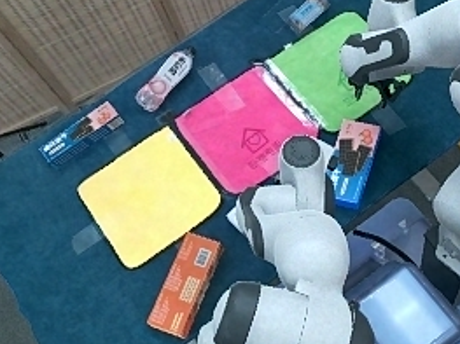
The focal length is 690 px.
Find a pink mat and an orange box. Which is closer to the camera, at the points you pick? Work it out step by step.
Pink mat: pixel (235, 124), depth ≈ 180.8 cm
Orange box: pixel (202, 254), depth ≈ 163.2 cm
Depths: 163.2 < 180.8
Closer: orange box
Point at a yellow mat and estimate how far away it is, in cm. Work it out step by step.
Pixel: (154, 194)
Edges: (99, 225), (191, 155)
Span in pixels = sqrt((191 - 99)^2 + (225 - 155)^2) = 116 px
Physical span ≈ 28.9 cm
Distance = focal length * physical span / span in pixels = 690 * 28.9 / 116 = 171.9 cm
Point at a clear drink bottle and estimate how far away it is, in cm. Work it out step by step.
Pixel: (151, 91)
Edges: (141, 106), (190, 52)
Span in pixels = sqrt((190 - 141)^2 + (106 - 52)^2) = 73 px
Physical span ≈ 19.9 cm
Distance = focal length * physical span / span in pixels = 690 * 19.9 / 73 = 188.1 cm
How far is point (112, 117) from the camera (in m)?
1.814
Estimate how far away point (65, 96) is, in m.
2.651
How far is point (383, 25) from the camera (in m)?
1.383
